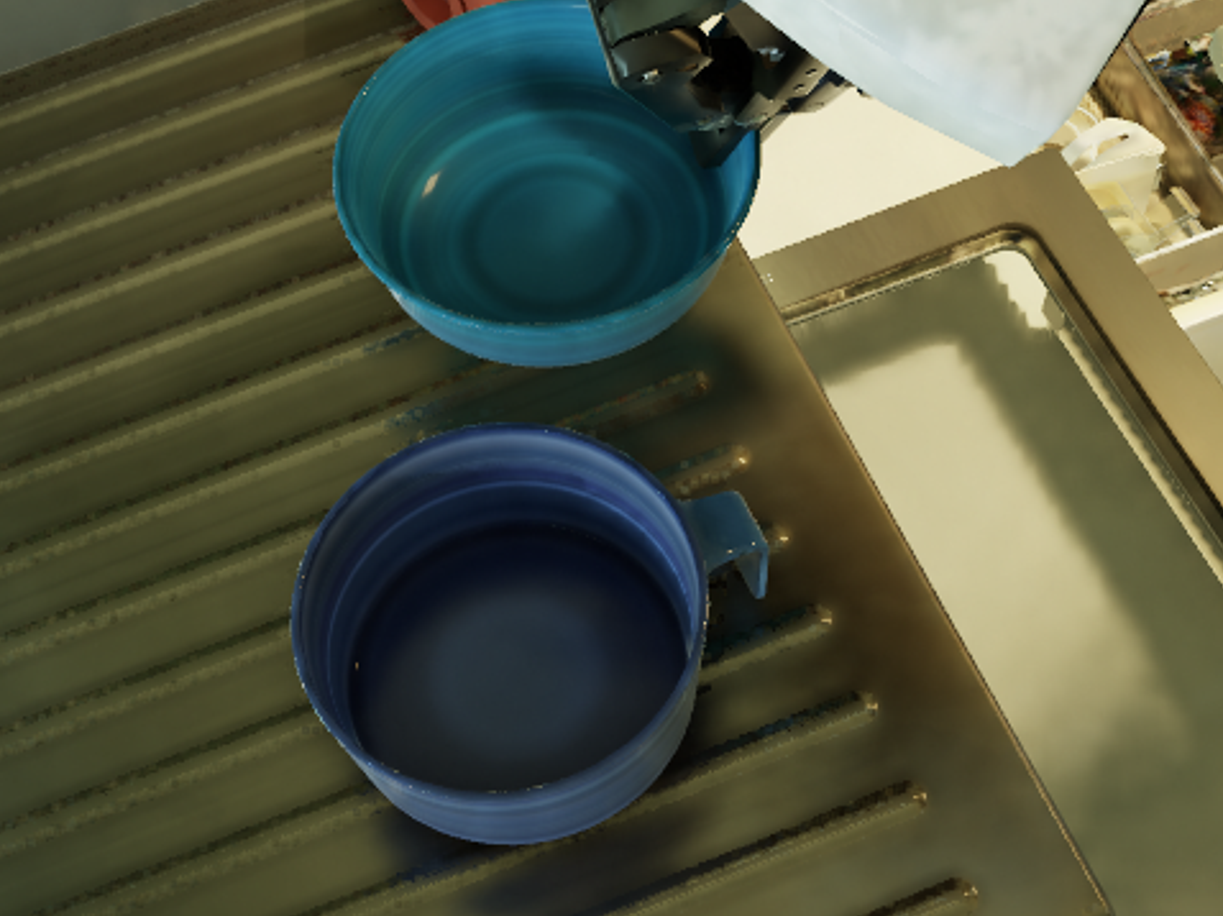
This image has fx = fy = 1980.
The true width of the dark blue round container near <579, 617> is 111 millimeters.
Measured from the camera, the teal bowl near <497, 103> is 594 millimeters away.
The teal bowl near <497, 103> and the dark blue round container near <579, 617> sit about 158 millimeters from each other.
